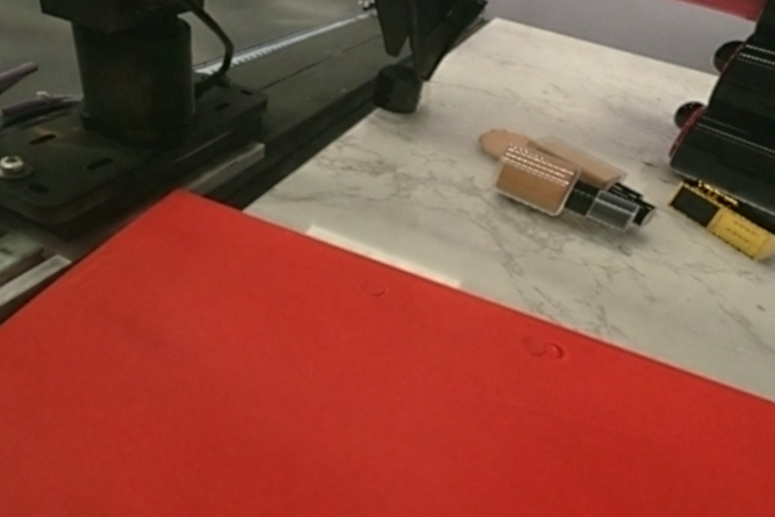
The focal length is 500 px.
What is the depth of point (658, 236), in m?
0.36
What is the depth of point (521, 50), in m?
0.77
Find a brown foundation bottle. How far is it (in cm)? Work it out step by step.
Pixel: (529, 171)
Opposite edges: (497, 162), (593, 203)
Apparent span = √((593 − 497)² + (203 − 162)²) = 104 px
Actual span ≈ 7.0 cm
Depth = focal length × actual span ÷ apparent span = 500 × 7.0 ÷ 104 = 33.7 cm
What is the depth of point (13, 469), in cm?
15.0
